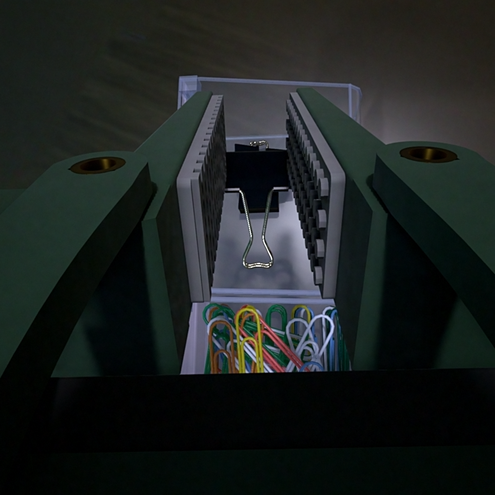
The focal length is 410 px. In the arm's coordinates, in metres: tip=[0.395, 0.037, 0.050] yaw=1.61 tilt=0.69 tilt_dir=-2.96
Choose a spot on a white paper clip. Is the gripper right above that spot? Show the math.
White paper clip: pixel (311, 322)
Going straight down, the gripper lands at: (275, 204)
Gap right in the image ≈ 0.014 m
Gap up in the image ≈ -0.055 m
Image right, in the arm's axes = (cos(yaw), sin(yaw)) = (cos(1.61), sin(1.61)) = (-0.039, 0.999)
Image up, in the arm's axes = (-sin(yaw), cos(yaw)) = (-0.999, -0.039)
Move = gap right × image right + gap up × image up = 0.014 × (-0.039, 0.999) + (-0.055) × (-0.999, -0.039) = (0.054, 0.016) m
Goal = tip + move = (0.395, 0.037) + (0.054, 0.016) = (0.449, 0.053) m
Distance to move = √(0.054² + 0.016²) = 0.056 m
Lined up (within 0.02 m)? 0.056 ≥ 0.02, so no
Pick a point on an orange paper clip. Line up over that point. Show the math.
Orange paper clip: pixel (226, 323)
Going straight down, the gripper lands at: (275, 204)
Gap right in the image ≈ -0.020 m
Gap up in the image ≈ -0.054 m
Image right, in the arm's axes = (cos(yaw), sin(yaw)) = (cos(1.61), sin(1.61)) = (-0.039, 0.999)
Image up, in the arm's axes = (-sin(yaw), cos(yaw)) = (-0.999, -0.039)
Move = gap right × image right + gap up × image up = -0.020 × (-0.039, 0.999) + (-0.054) × (-0.999, -0.039) = (0.055, -0.018) m
Goal = tip + move = (0.395, 0.037) + (0.055, -0.018) = (0.450, 0.019) m
Distance to move = √(0.055² + (-0.018)²) = 0.058 m
Lined up before the move (within 0.02 m)? 0.058 ≥ 0.02, so no
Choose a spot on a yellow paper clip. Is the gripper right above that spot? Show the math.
Yellow paper clip: pixel (237, 323)
Going straight down, the gripper lands at: (275, 204)
Gap right in the image ≈ -0.016 m
Gap up in the image ≈ -0.054 m
Image right, in the arm's axes = (cos(yaw), sin(yaw)) = (cos(1.61), sin(1.61)) = (-0.039, 0.999)
Image up, in the arm's axes = (-sin(yaw), cos(yaw)) = (-0.999, -0.039)
Move = gap right × image right + gap up × image up = -0.016 × (-0.039, 0.999) + (-0.054) × (-0.999, -0.039) = (0.055, -0.014) m
Goal = tip + move = (0.395, 0.037) + (0.055, -0.014) = (0.450, 0.023) m
Distance to move = √(0.055² + (-0.014)²) = 0.057 m
Lined up (within 0.02 m)? 0.057 ≥ 0.02, so no
